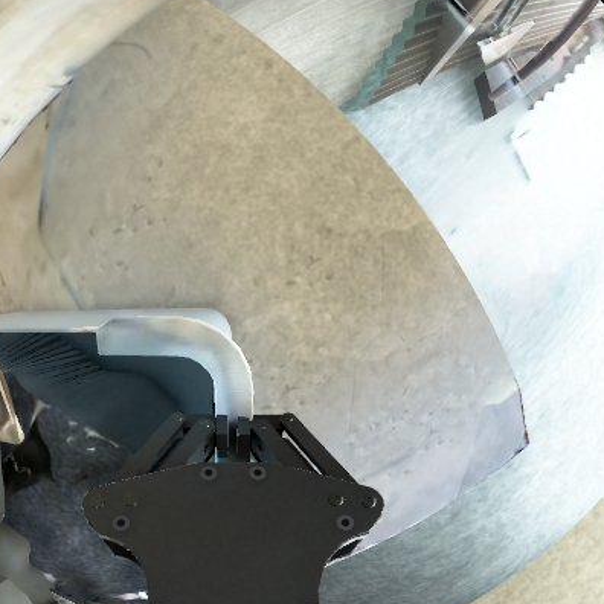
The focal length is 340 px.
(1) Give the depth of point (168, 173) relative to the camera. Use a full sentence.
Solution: In this image, the depth of point (168, 173) is roughly 0.215 m.
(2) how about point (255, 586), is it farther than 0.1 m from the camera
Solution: No.
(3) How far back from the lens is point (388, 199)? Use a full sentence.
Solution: Point (388, 199) lies at roughly 0.228 m from the camera.
